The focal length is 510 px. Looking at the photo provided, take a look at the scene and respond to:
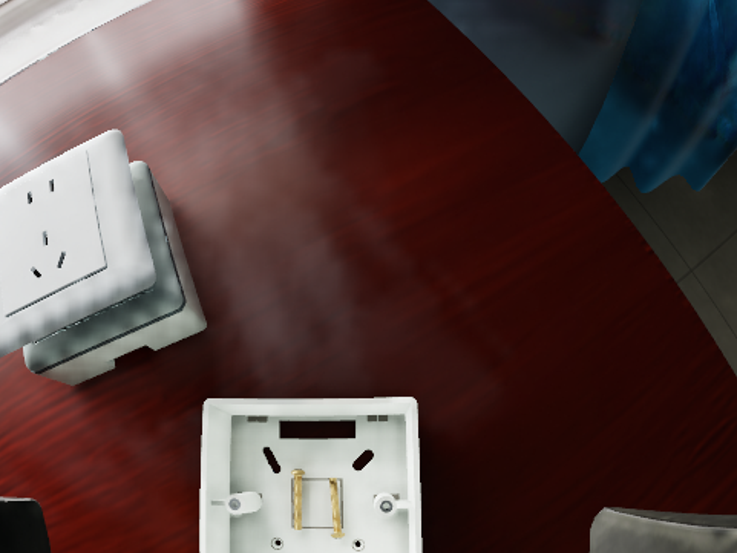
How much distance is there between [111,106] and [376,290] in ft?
0.752

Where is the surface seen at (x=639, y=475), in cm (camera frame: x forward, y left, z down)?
(21.4, -13.4, 9.8)

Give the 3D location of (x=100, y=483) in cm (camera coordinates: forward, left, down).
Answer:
(21.8, 13.5, 10.5)

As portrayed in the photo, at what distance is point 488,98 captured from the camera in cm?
30.1

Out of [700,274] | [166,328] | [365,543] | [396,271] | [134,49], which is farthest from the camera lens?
[700,274]

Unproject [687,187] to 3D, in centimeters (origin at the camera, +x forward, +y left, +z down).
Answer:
(113.0, -82.8, -22.8)

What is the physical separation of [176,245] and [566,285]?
203 mm

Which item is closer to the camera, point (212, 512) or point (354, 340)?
point (212, 512)

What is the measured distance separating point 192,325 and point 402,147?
0.501 feet

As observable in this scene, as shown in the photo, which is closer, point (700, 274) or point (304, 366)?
point (304, 366)

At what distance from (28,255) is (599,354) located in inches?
10.75

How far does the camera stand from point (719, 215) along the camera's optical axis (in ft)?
3.604

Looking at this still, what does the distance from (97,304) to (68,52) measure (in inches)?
11.25

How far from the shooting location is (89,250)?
0.606ft

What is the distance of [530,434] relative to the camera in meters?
0.225

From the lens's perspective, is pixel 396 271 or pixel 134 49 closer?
pixel 396 271

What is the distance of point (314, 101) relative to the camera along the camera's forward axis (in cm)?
30.3

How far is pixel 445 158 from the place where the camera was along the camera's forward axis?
28.4cm

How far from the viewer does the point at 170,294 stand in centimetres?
21.0

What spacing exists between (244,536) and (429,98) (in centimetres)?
26.5

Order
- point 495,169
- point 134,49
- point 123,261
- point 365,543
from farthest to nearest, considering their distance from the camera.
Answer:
point 134,49
point 495,169
point 365,543
point 123,261

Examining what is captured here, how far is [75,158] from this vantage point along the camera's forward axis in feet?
0.667

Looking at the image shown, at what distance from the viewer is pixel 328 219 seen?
27.0cm
